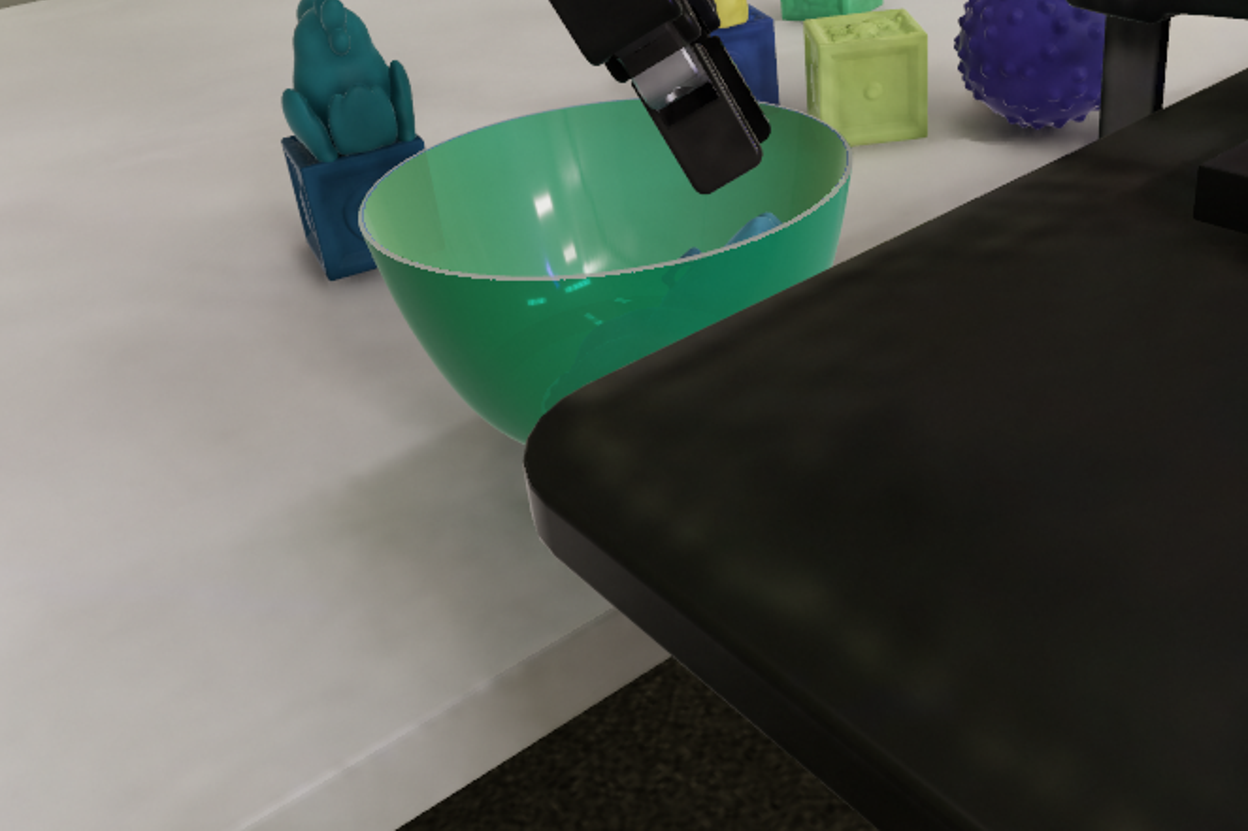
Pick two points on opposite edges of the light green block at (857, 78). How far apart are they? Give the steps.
Actual size ≈ 6.4 cm
Edge pixels: (806, 81), (927, 74)
Apparent size = √((927 - 806)² + (81 - 74)²) = 121 px
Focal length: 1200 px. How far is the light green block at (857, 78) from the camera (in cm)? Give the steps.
Distance = focal length × actual size / apparent size = 1200 × 6.4 / 121 = 63.5 cm
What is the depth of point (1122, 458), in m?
0.180
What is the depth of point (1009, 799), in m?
0.129
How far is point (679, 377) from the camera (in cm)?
21.5
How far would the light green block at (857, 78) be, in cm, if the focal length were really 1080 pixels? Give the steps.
Distance = focal length × actual size / apparent size = 1080 × 6.4 / 121 = 57.1 cm
